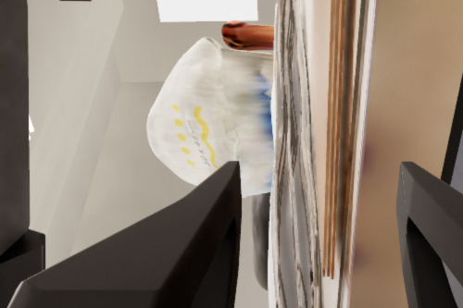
Q: What is the Euclidean distance from the gripper fingertips to the point at x=13, y=2? Roughly is fine. Don't use digits.
A: ten inches
Q: sideways offset the point at x=18, y=2 vs gripper
Roughly is fine. Don't use digits.
A: left: six inches
Q: What's the approach-axis offset to the point at x=18, y=2 from the fingertips? Roughly is fine. Don't use digits.
A: eight inches
